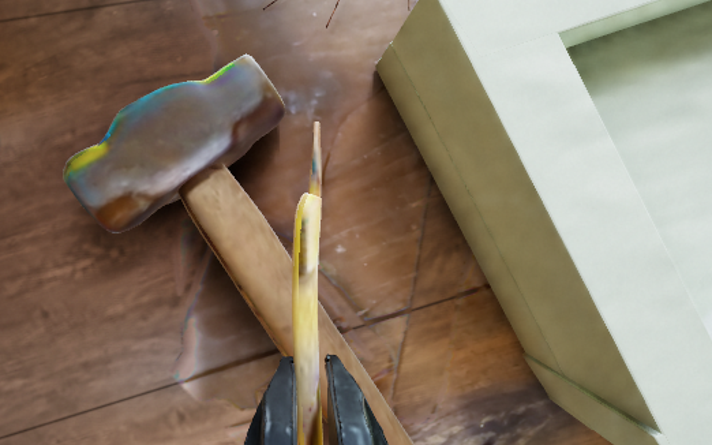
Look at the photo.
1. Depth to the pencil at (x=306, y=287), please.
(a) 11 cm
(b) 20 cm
(a) 11 cm
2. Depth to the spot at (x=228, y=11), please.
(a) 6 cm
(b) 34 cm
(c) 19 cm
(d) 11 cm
(c) 19 cm
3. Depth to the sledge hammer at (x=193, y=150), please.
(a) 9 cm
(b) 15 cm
(b) 15 cm
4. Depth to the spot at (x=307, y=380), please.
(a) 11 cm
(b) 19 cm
(a) 11 cm
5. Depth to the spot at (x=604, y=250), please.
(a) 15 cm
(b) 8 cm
(a) 15 cm
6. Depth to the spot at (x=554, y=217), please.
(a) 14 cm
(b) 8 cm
(a) 14 cm
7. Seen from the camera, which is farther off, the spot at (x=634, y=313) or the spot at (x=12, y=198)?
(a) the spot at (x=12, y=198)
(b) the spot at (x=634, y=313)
(a) the spot at (x=12, y=198)
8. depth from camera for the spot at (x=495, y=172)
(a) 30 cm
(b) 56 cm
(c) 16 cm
(c) 16 cm
